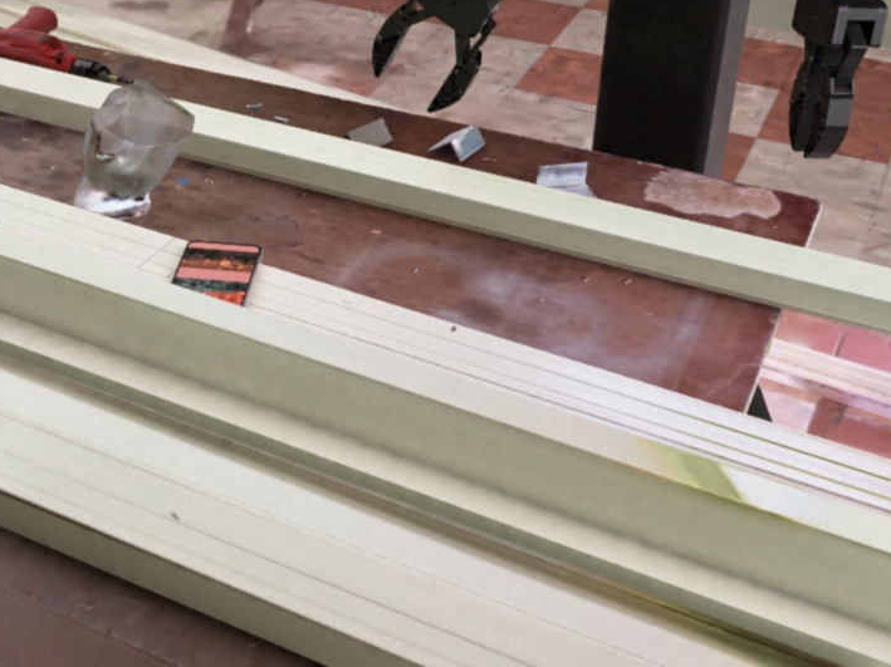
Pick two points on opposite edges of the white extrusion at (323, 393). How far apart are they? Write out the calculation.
Real span ≈ 7.4 cm
Edges: (313, 423), (343, 340)
Apparent span = √((343 - 313)² + (423 - 340)²) = 88 px
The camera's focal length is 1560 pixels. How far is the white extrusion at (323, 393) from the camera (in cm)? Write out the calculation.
Depth = focal length · real span / apparent span = 1560 · 7.4 / 88 = 131.2 cm
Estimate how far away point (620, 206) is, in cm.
162.9
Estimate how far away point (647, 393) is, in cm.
133.7
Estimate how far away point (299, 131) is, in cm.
177.1
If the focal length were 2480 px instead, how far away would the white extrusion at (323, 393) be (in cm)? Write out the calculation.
Depth = focal length · real span / apparent span = 2480 · 7.4 / 88 = 208.5 cm
